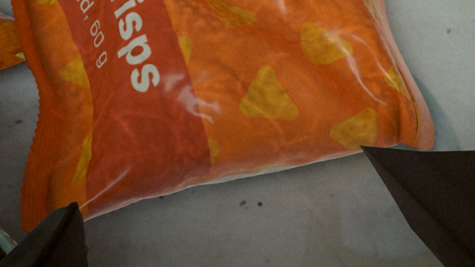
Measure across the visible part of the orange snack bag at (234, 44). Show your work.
Actual size: about 12.2 cm
Opposite edges: (32, 71), (388, 25)
Apparent size = sqrt((388 - 32)^2 + (71 - 25)^2) = 359 px
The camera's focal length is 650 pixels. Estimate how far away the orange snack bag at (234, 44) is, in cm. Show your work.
Depth = focal length * actual size / apparent size = 650 * 12.2 / 359 = 22.1 cm
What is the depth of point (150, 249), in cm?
21.7
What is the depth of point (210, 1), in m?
0.22
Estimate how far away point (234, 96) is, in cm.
20.2
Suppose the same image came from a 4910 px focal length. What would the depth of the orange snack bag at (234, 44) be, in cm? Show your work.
Depth = focal length * actual size / apparent size = 4910 * 12.2 / 359 = 166.9 cm
